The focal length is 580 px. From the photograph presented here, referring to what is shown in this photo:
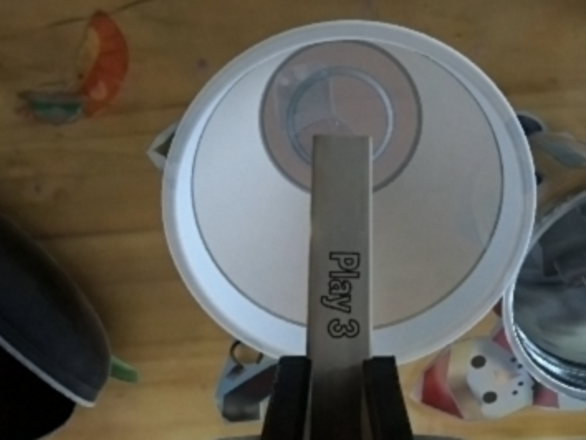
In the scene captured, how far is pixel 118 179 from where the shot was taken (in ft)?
1.08

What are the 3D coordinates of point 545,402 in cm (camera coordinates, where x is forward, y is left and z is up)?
(37.0, -16.5, -12.0)

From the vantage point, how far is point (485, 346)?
1.170ft

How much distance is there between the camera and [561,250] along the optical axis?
0.914 feet

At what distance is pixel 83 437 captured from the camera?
399mm

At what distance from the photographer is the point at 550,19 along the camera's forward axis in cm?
28.3

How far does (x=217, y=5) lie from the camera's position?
291 mm

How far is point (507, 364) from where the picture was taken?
0.36m

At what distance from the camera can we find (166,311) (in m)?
0.36

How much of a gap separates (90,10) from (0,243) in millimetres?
123

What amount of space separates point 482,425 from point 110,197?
27.6cm

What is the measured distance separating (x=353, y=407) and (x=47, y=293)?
23.4cm

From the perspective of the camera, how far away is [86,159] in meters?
0.33

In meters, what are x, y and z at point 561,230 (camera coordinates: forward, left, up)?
(0.278, -0.132, -0.005)

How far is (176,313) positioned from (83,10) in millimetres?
174

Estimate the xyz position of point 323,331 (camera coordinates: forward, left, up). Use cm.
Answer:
(12.2, -0.7, -2.3)
